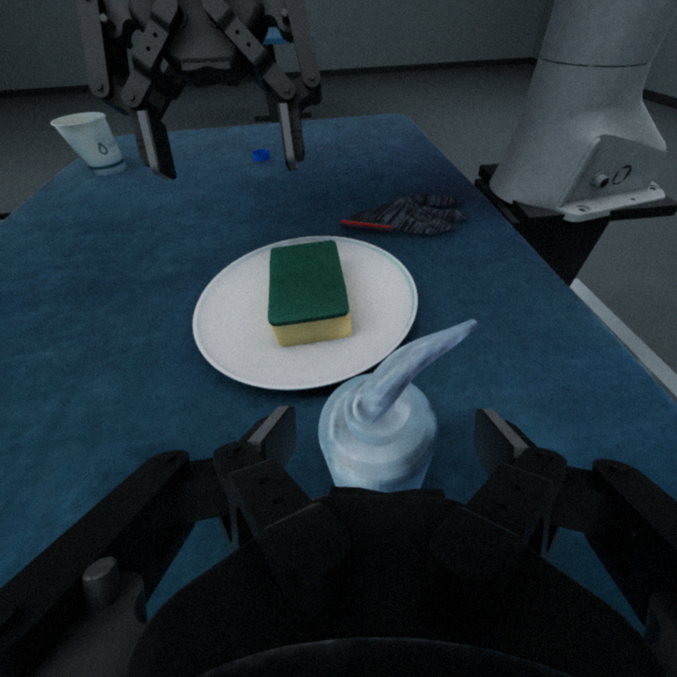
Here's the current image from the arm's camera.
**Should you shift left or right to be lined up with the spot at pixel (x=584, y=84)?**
right

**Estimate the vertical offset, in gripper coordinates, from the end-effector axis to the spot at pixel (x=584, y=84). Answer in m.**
up by 0.272 metres

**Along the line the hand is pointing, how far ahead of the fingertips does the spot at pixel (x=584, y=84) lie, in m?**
around 0.214 metres

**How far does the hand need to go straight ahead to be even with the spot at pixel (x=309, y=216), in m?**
around 0.290 metres

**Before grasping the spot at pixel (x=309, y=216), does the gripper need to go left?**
yes

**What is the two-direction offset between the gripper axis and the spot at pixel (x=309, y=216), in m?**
left by 0.100 metres, up by 0.164 metres

